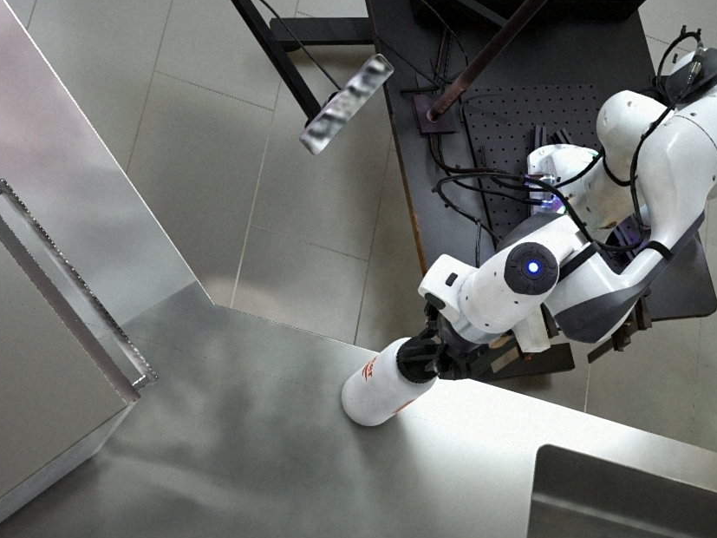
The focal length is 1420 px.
**Question:** I need to know which is nearer the camera, the spot at (361, 309) or the white water bottle at pixel (387, 394). Reply in plain English.
**Answer:** The white water bottle at pixel (387, 394) is the nearer one.

**Question:** Determine whether the spot at (511, 35) is located at a distance greater than 3 ft from the camera. Answer yes or no.
**Answer:** yes

**Question:** how far between the white water bottle at pixel (387, 394) and the spot at (511, 35)
Reply in plain English.
**Answer:** Just about 2.2 ft.

**Question:** Pick the nearer of the spot at (495, 300) and the spot at (498, 180). Reply in plain English.
**Answer:** Closer: the spot at (495, 300)

**Question:** How far is the spot at (107, 140) from me, looking through this camera? Reply in plain English.
**Answer:** Estimated at 10.6 ft.

**Question:** Distance to the spot at (244, 68) exceeds distance to the spot at (486, 448) by how much? Reply in plain English.
**Answer:** 3.5 ft, approximately.

